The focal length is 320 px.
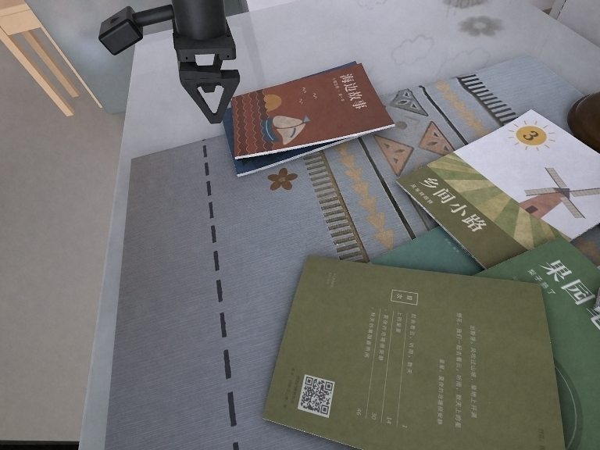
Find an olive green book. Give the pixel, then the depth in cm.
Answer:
(366,372), 28.6 cm

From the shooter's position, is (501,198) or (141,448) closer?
(141,448)

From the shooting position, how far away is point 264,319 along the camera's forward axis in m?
0.342

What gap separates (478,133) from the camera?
0.452 m

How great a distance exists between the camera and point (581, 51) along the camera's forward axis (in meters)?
0.527

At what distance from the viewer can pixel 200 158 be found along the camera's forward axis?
1.631ft

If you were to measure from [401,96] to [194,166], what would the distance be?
342 mm

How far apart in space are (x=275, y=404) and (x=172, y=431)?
0.098 meters

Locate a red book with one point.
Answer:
(338,107)

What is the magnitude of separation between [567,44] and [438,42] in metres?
0.202

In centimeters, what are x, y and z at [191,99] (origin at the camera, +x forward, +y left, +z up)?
(59.5, 20.0, 23.0)

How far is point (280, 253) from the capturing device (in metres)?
0.385

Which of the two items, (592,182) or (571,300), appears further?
(592,182)

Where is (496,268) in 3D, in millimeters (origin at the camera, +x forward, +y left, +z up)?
(320, -194, -43)

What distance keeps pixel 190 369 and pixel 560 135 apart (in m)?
0.524

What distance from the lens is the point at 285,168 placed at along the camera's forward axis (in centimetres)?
46.2

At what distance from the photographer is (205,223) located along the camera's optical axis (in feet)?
1.393

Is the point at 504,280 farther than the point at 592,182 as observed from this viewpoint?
No

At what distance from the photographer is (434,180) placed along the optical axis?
405mm
